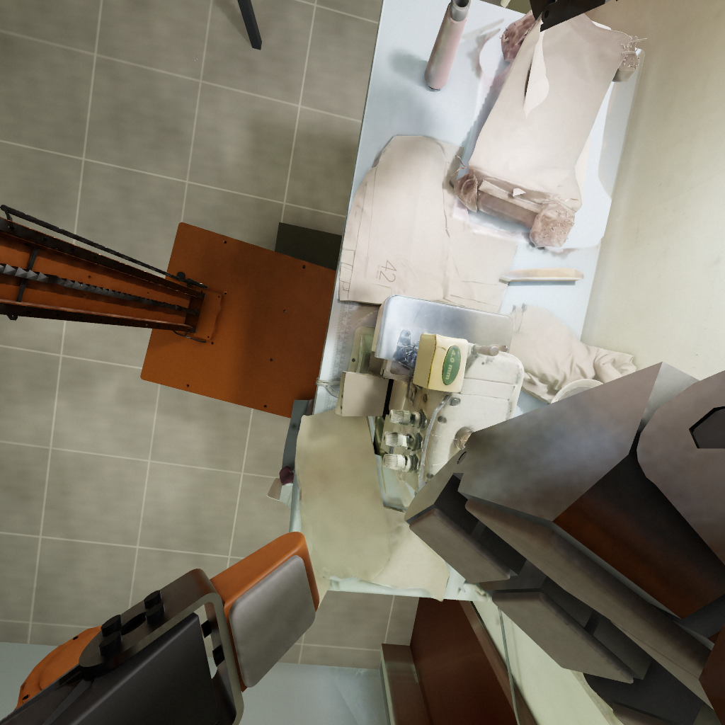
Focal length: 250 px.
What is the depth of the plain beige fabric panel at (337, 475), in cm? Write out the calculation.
Real span ≈ 33.1 cm
Edges: (326, 411), (354, 570)
Span in pixels = √((354 − 326)² + (570 − 411)²) = 161 px
Distance = focal length × real span / span in pixels = 250 × 33.1 / 161 = 51.4 cm
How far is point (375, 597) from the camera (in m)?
1.351
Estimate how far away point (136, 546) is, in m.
1.244
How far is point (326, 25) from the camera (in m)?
1.151
